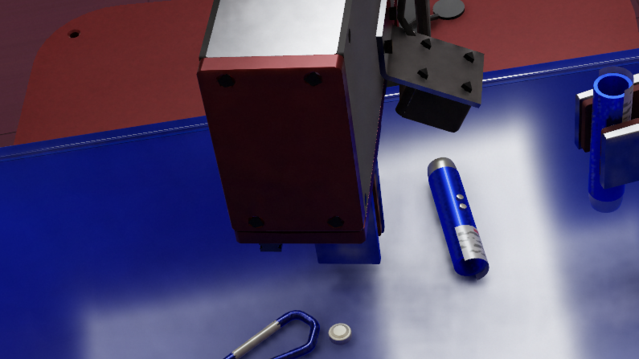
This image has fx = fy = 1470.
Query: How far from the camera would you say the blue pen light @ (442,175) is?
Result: Approximately 60.7 centimetres.
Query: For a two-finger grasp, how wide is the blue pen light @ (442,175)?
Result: Approximately 1.3 centimetres.
